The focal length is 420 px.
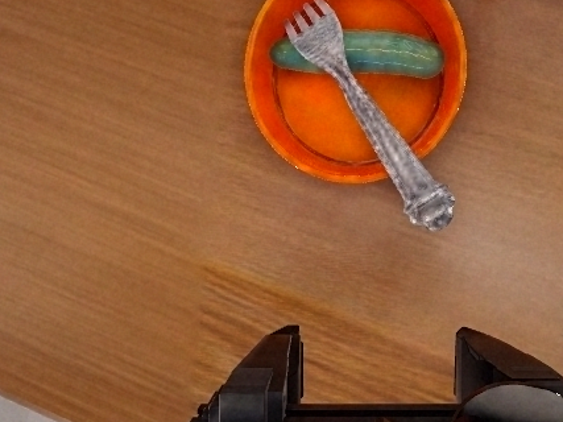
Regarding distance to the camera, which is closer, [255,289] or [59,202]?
[255,289]

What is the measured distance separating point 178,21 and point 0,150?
0.123 m

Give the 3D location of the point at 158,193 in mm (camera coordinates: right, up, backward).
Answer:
(-63, 9, -231)

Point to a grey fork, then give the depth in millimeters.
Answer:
(419, 197), 163 millimeters

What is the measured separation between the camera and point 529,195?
0.184 m

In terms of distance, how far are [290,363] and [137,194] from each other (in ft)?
0.479

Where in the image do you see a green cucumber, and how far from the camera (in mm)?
(390,46), 170 mm

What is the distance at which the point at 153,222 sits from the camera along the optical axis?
9.21 inches

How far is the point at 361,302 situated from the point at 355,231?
0.121ft

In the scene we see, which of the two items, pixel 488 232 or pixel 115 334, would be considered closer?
pixel 488 232

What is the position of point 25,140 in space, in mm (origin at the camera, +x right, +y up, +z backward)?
(-135, 38, -245)

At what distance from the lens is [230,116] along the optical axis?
21.4cm

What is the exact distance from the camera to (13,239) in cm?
25.7

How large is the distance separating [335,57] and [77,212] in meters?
0.163

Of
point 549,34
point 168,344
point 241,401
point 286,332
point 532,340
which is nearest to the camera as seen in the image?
point 241,401

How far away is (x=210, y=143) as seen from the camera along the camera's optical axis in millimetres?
219

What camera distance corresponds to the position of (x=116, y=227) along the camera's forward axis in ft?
0.787

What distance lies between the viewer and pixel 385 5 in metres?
0.185

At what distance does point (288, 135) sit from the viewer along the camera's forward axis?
0.656ft
